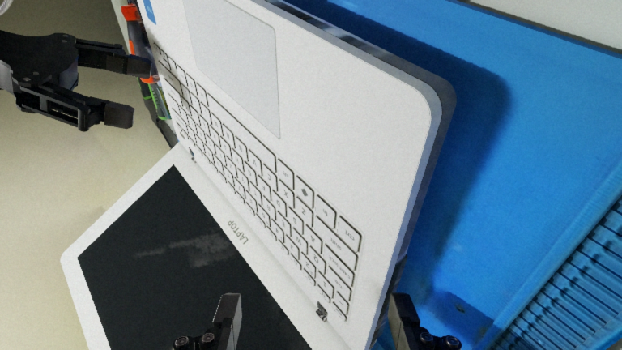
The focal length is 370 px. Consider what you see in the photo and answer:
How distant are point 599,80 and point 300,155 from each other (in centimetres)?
12.6

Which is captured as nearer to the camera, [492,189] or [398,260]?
[492,189]

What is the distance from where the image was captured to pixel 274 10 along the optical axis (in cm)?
15.7

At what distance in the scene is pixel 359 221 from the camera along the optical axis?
0.557 feet

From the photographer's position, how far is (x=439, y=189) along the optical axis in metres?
0.151

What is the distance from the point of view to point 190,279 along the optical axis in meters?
0.326

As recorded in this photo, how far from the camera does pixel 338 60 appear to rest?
0.134 metres

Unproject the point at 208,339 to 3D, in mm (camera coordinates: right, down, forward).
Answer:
(-40, 64, 143)

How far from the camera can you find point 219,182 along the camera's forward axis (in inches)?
13.61

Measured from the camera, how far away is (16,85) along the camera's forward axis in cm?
27.3

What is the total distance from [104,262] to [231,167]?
0.636 ft

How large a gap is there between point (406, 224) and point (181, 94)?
0.803 feet

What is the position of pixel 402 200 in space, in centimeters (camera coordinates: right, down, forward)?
(3.5, 1.0, 13.8)

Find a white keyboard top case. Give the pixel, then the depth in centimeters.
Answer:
[283,151], 20.4 centimeters

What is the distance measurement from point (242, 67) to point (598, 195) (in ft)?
0.547

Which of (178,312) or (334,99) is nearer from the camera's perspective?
(334,99)

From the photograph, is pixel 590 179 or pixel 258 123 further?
pixel 258 123

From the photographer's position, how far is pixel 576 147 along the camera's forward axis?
0.102 m
